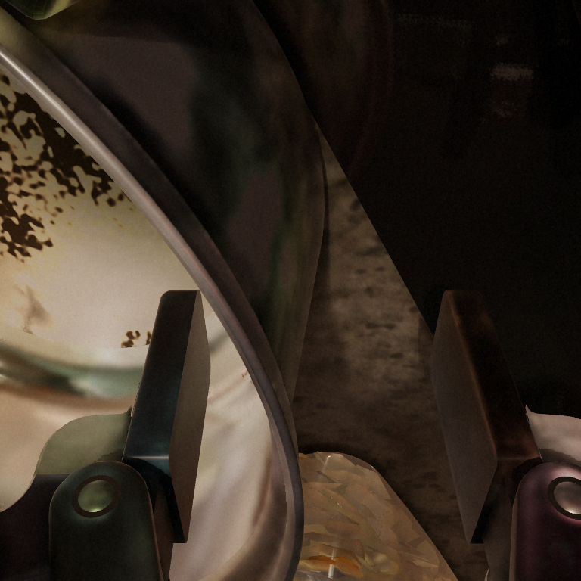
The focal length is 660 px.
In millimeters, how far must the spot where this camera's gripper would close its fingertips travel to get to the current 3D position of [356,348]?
74

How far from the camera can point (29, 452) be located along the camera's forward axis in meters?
0.201

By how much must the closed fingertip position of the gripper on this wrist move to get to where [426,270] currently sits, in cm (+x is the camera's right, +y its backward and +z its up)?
(3.0, -4.6, 1.1)

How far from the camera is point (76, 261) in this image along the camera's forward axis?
0.189 meters

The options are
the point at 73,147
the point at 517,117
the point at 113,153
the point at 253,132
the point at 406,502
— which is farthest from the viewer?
the point at 406,502

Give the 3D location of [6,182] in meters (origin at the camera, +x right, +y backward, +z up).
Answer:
(-0.076, -0.176, 0.029)

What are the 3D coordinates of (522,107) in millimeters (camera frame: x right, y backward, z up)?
(49, -139, 39)

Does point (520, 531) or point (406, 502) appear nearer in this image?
point (520, 531)

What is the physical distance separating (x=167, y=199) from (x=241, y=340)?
1.7 cm

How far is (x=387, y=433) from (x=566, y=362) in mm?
63

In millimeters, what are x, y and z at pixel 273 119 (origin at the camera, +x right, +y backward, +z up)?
(-3, -118, 31)

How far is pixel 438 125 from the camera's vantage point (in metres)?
0.145

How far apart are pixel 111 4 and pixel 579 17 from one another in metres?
0.073

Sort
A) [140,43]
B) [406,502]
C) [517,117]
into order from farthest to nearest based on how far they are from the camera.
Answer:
[406,502] > [517,117] > [140,43]

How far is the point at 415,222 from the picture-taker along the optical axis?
16.2cm

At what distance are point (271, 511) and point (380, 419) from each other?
10.7 centimetres

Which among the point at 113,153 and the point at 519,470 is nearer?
the point at 113,153

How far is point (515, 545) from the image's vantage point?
76mm

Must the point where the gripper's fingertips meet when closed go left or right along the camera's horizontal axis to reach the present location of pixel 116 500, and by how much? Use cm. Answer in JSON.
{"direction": "left", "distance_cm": 2.6}

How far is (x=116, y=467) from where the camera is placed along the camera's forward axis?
83 mm

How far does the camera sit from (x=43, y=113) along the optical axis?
6.33 inches

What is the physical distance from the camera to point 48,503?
0.085 meters

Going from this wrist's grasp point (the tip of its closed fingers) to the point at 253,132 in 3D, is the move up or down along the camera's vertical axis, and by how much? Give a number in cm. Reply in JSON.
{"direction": "up", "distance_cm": 3.2}

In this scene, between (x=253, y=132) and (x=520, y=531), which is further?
(x=253, y=132)

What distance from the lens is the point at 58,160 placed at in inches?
6.63

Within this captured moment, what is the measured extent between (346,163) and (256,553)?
0.088m

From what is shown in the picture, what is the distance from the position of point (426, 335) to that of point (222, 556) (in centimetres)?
8.4
